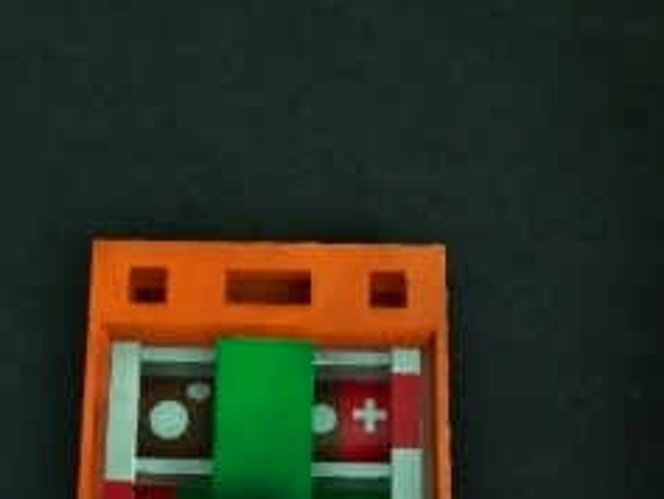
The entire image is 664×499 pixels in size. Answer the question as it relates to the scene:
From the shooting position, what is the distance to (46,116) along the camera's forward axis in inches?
13.28

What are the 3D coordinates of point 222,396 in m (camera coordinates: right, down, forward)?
(-0.022, 0.030, 0.278)

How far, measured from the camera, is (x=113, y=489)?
27.4 cm

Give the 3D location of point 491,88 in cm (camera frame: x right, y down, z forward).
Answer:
(3.9, -3.9, 34.5)

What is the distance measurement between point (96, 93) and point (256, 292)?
7.5cm

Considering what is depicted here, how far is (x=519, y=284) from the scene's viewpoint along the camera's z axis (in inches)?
12.86

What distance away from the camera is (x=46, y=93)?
339mm

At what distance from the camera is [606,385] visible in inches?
12.54

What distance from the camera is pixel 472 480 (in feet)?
1.014

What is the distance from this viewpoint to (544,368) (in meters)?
0.319

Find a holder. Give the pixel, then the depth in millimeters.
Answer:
[267,497], 271 millimeters

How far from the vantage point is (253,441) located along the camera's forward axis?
10.83 inches
